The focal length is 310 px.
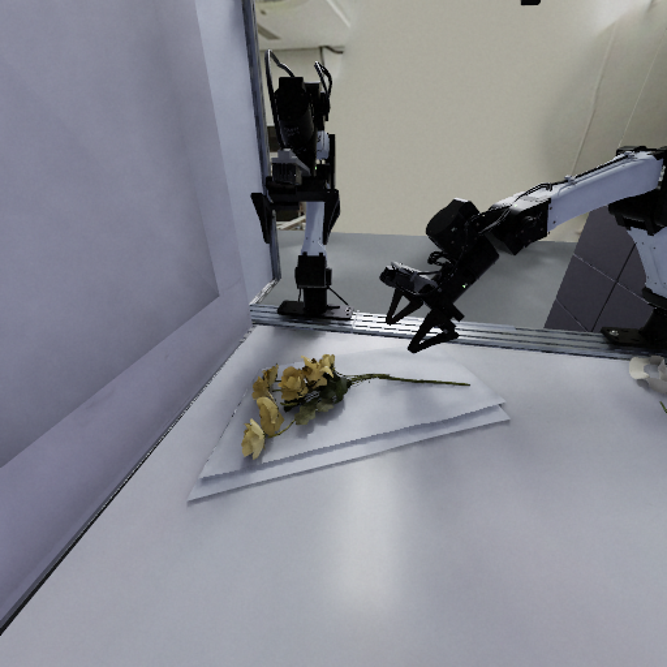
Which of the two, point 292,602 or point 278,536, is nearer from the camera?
point 292,602

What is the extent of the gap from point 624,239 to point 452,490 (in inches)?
66.50

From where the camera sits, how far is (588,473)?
452 millimetres

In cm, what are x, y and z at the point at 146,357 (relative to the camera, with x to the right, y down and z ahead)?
(-28.9, 3.7, 47.9)

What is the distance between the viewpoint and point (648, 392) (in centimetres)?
59.7

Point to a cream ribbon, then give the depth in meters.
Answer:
(637,365), 0.664 meters

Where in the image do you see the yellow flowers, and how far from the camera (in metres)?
(295, 378), 0.547 metres

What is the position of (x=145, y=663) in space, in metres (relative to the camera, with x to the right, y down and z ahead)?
(-0.175, 0.306, 0.288)

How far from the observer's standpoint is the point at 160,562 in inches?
14.10

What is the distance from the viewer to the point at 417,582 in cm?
34.0

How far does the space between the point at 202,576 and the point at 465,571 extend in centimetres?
29.5

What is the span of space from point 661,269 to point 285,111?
72.2 cm

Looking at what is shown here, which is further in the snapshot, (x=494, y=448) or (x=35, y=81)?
(x=494, y=448)

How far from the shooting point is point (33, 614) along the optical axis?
319 mm

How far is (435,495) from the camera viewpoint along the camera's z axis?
0.424 m

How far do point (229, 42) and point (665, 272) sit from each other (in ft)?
3.384

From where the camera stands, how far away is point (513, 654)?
292 millimetres

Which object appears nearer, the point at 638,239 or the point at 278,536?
the point at 278,536

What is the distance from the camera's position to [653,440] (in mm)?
500
